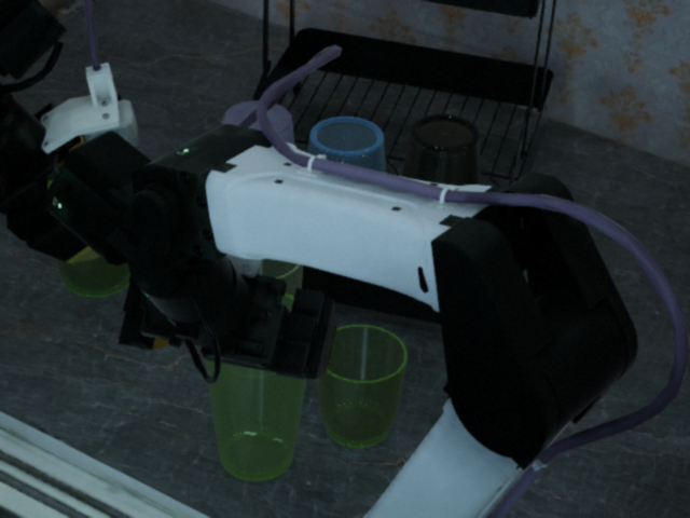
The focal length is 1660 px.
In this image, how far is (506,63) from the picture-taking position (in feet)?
5.77

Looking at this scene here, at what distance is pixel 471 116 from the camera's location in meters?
1.80

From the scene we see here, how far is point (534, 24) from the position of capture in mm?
1770

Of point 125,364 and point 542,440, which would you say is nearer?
point 542,440

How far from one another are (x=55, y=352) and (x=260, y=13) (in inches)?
25.67

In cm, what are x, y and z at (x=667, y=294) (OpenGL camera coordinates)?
(16.2, -1.8, -83.5)

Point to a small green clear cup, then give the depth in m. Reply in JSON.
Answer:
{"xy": [367, 399], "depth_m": 1.321}

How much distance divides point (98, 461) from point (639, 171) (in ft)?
2.24

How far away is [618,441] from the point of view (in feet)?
4.53

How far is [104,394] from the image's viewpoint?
1.41m

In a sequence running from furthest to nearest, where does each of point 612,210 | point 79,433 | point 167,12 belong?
point 167,12
point 612,210
point 79,433

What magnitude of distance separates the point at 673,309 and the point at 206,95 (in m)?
1.05

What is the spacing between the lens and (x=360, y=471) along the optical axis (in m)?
1.34

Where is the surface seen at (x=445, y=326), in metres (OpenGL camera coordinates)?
(0.052, -0.035, -0.866)

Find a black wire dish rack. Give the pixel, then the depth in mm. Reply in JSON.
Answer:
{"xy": [398, 65], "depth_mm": 1793}

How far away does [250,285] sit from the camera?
1.15m

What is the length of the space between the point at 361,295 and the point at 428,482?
51.4cm

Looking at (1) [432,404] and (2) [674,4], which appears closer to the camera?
(1) [432,404]

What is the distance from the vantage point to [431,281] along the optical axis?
34.55 inches
